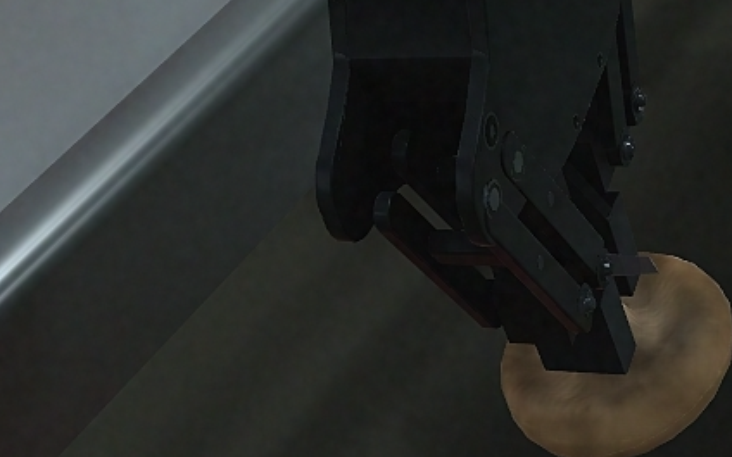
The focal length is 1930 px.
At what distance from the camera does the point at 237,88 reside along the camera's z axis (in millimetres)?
489

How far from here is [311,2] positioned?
0.507 metres

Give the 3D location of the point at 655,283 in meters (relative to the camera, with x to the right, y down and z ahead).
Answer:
(0.053, 0.010, 0.352)

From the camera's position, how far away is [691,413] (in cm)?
33.4

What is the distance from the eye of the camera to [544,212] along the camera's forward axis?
289 millimetres

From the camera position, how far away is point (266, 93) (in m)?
0.501

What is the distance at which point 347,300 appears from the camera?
4.920 ft

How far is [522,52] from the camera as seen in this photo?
28.0 centimetres

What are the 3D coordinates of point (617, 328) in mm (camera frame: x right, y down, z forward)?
(43, 17, 328)

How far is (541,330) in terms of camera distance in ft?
1.018

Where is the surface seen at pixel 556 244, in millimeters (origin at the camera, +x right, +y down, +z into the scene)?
(30, 2, 299)

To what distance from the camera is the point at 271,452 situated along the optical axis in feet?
4.600
